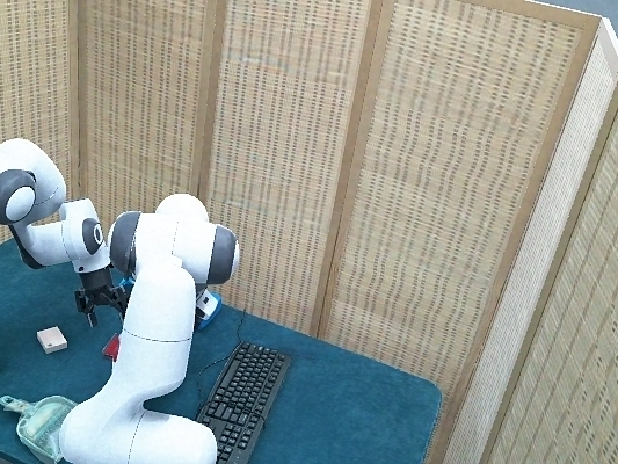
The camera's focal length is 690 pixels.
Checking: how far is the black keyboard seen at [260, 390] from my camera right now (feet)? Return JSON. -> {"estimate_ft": 5.7}
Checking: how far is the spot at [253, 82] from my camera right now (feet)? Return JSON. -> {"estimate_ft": 6.6}
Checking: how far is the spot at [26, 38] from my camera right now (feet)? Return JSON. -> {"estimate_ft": 6.9}
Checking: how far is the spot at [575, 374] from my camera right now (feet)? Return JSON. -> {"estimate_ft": 4.2}
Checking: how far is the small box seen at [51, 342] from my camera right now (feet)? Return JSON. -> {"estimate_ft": 5.8}
